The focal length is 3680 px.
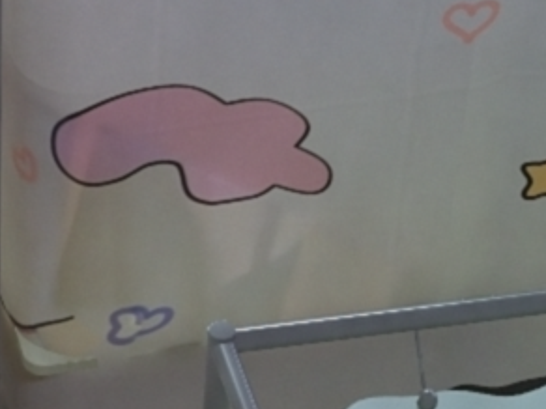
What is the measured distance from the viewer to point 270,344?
2878mm

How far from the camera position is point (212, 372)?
2889 mm

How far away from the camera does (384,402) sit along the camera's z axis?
2.894 m

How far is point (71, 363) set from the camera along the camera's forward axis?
4349 millimetres
